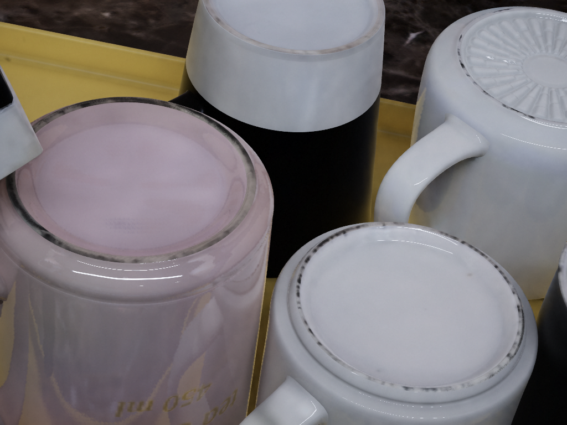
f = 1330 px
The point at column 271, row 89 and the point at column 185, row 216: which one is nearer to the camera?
point at column 185, row 216
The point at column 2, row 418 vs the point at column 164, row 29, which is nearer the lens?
point at column 2, row 418
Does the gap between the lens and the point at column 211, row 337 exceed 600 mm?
Nope.
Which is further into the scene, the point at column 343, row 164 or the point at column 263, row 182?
point at column 343, row 164
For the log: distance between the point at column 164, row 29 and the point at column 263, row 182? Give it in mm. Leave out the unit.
268
